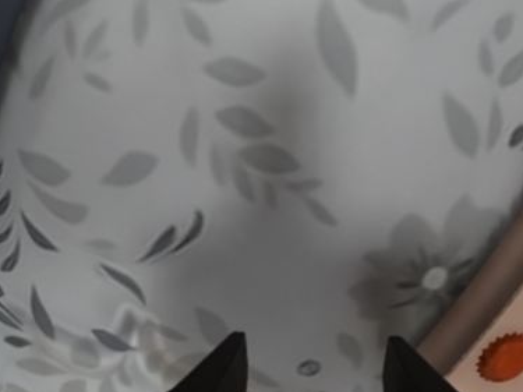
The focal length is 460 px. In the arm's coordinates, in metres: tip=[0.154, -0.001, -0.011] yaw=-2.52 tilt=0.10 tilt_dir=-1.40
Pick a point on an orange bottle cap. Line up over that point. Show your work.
Orange bottle cap: at (502, 360)
Where the gripper would land: (309, 228)
Error right in the picture ≈ 0.093 m
Error up in the picture ≈ -0.066 m
Picture right, in the arm's axes = (cos(yaw), sin(yaw)) = (cos(-2.52), sin(-2.52)) = (-0.813, -0.582)
Picture up, in the arm's axes = (-sin(yaw), cos(yaw)) = (0.582, -0.813)
Move = error right × picture right + error up × picture up = 0.093 × (-0.813, -0.582) + (-0.066) × (0.582, -0.813) = (-0.114, 0.000) m
Goal = tip + move = (0.154, -0.001) + (-0.114, 0.000) = (0.040, -0.001) m
Length of the move = √((-0.114)² + 0.000²) = 0.114 m
Lined up before moving (within 0.02 m)? 0.114 ≥ 0.02, so no
